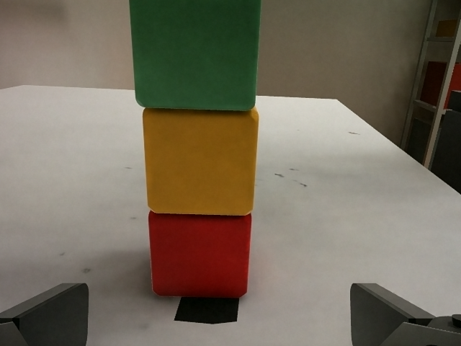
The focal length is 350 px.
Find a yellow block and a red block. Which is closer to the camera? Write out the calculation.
Yellow block: at (190, 166), depth ≈ 14.7 cm
Red block: at (203, 269), depth ≈ 16.8 cm
Compare the depths: 14.7 < 16.8
Answer: yellow block
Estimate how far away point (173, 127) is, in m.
0.141
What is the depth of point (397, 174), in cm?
35.4
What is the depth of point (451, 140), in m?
0.461
